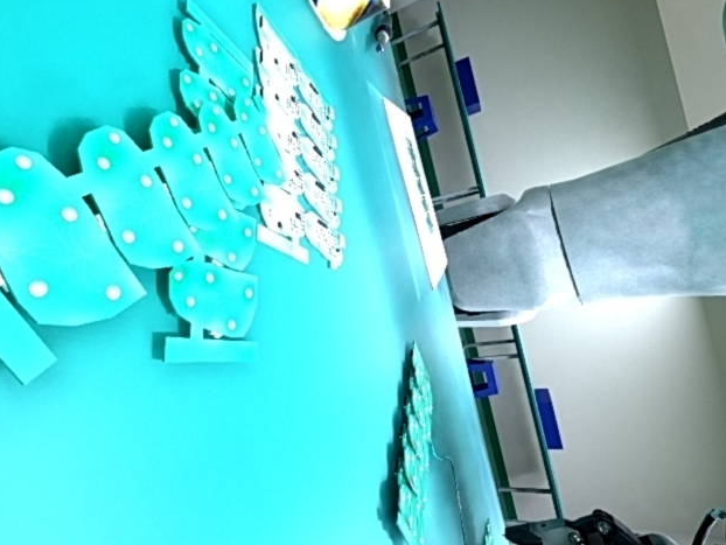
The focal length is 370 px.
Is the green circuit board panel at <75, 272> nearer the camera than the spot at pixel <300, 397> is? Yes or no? yes
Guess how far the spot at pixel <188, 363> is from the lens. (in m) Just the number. 0.09
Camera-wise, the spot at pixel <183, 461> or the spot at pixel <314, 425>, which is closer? spot at pixel <183, 461>
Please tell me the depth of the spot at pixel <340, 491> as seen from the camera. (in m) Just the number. 0.15
